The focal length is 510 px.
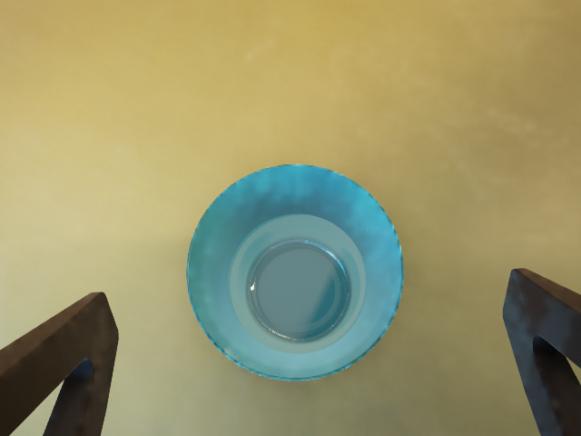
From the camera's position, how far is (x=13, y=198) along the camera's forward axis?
0.273m

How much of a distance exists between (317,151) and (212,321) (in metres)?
0.124

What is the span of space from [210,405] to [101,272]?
0.087m

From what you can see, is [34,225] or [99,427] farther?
[34,225]

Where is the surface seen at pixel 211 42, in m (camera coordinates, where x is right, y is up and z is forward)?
(-0.045, 0.101, 0.292)

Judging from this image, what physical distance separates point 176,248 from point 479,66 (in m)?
0.193

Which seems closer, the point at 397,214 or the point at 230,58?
the point at 397,214

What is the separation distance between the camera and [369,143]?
0.273 meters

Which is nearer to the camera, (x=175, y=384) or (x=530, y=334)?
(x=530, y=334)

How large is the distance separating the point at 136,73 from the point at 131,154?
49 millimetres

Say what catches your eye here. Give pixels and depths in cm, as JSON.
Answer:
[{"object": "blue plastic cup", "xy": [306, 258], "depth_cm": 22.1}]

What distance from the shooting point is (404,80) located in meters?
0.282

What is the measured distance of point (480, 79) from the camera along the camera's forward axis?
28.0 cm

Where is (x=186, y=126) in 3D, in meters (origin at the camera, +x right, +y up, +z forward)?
(-0.057, 0.050, 0.280)

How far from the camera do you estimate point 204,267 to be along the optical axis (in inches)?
7.54

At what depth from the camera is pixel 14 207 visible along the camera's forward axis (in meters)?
0.272

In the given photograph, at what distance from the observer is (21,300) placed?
25.9cm

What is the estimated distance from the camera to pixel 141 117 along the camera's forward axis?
0.925 ft
